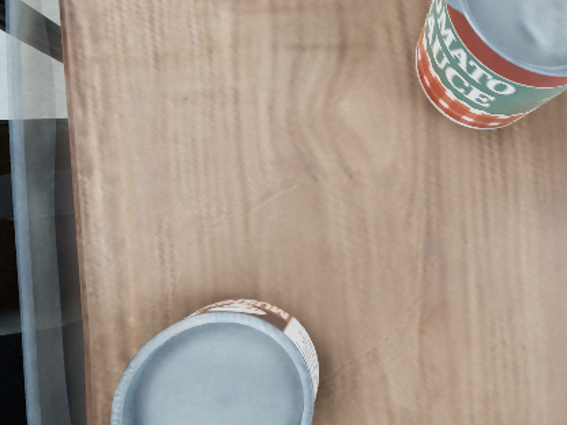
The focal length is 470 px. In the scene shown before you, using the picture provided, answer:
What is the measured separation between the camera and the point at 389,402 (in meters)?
0.207

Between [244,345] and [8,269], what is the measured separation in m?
0.727

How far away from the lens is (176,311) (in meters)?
0.222

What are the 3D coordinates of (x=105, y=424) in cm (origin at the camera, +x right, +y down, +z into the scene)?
(-6.0, 8.2, 22.6)

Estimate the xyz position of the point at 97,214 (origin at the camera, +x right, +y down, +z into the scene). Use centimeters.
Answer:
(-6.6, -0.1, 22.8)

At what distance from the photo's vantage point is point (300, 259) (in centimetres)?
21.4

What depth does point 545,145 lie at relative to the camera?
196mm

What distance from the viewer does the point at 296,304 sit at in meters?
0.214

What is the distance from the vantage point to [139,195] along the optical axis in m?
0.226

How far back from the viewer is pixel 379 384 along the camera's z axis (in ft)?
0.682

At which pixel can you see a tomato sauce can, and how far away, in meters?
(480,86), 0.150 meters

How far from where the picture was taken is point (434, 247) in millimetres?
205
